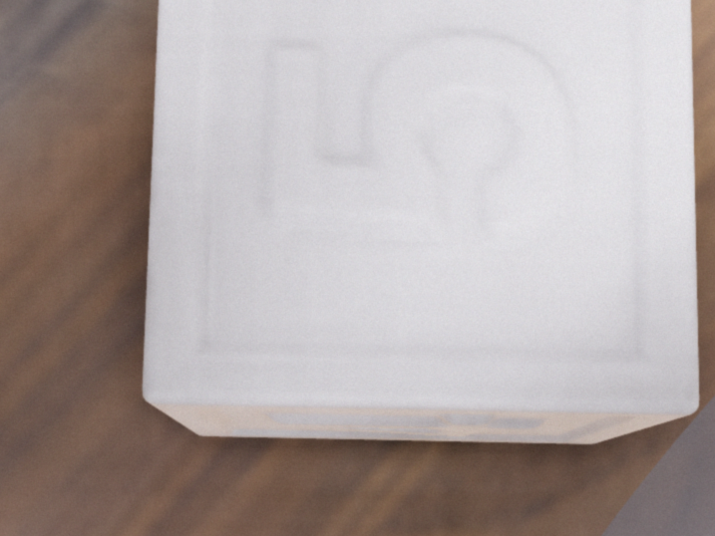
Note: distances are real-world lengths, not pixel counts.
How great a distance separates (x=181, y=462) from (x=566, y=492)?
49 millimetres

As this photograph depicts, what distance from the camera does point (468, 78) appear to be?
0.13 metres

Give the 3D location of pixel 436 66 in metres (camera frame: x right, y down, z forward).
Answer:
(0.007, -0.019, 0.134)

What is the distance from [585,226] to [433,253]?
0.047ft

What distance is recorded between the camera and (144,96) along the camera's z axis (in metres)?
0.19

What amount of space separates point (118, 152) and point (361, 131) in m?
0.06

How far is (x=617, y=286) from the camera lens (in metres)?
0.13

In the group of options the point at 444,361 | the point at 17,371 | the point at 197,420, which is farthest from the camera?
the point at 17,371

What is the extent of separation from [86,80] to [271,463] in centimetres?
5.6

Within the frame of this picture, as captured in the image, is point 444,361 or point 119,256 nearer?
point 444,361

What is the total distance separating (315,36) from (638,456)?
75 millimetres

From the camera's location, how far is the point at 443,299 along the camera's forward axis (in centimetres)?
13.1

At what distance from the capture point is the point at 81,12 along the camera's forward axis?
0.618ft

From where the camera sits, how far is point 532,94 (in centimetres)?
13.3

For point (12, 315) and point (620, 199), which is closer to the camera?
point (620, 199)

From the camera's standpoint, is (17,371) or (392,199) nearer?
(392,199)

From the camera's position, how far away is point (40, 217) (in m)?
0.18

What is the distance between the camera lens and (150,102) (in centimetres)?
18.6

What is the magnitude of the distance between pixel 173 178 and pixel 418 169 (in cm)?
2.3

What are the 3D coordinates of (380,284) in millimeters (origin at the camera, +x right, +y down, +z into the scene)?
(2, 2, 131)

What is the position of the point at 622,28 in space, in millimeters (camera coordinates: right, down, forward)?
(25, -23, 136)

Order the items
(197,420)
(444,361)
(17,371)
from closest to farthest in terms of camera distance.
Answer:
(444,361) < (197,420) < (17,371)

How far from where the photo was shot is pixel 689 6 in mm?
136
